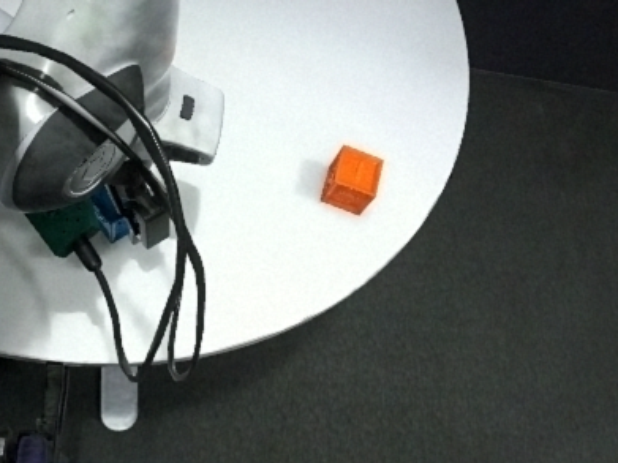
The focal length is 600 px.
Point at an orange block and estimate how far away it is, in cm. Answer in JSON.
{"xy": [351, 166], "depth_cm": 70.5}
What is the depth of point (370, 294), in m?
1.56
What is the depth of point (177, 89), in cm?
46.0
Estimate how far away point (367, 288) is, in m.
1.56
